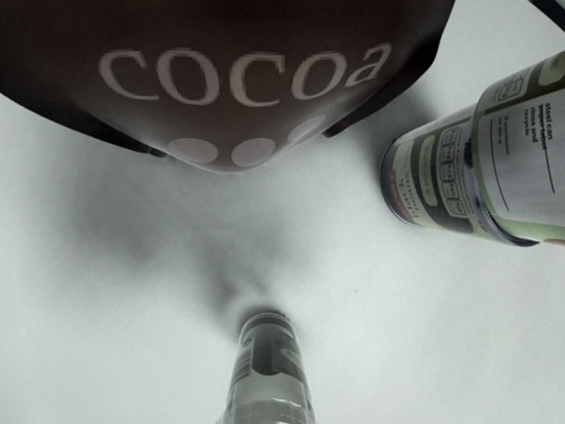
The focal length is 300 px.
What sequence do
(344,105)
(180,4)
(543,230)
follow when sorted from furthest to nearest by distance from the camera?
1. (344,105)
2. (543,230)
3. (180,4)

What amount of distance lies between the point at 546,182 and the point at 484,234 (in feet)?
0.184

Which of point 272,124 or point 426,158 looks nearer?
point 272,124

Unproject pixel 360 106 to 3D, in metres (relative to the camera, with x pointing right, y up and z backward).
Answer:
(0.040, 0.055, -0.145)

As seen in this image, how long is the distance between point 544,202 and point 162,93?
0.401 feet

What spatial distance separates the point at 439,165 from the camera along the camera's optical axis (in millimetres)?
127

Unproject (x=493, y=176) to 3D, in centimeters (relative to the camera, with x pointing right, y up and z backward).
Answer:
(7.6, 1.4, -8.9)

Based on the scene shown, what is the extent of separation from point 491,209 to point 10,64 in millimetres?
167

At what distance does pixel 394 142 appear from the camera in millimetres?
202

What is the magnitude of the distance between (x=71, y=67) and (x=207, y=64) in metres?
0.040

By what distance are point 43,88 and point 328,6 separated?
85mm

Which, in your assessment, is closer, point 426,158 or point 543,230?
point 543,230

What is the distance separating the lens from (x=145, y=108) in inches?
3.44

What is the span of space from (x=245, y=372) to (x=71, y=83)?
142 millimetres

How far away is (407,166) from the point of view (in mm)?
163

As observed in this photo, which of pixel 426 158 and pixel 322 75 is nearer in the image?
pixel 322 75

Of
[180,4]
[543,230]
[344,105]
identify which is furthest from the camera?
[344,105]

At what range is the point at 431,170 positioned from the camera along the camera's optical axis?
0.445 feet

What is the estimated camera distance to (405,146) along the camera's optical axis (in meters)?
0.172

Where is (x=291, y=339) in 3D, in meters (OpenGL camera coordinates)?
(0.006, -0.079, -0.174)

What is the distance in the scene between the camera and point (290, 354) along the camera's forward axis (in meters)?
0.152

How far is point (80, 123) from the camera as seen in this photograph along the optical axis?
97mm

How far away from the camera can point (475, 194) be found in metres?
0.105
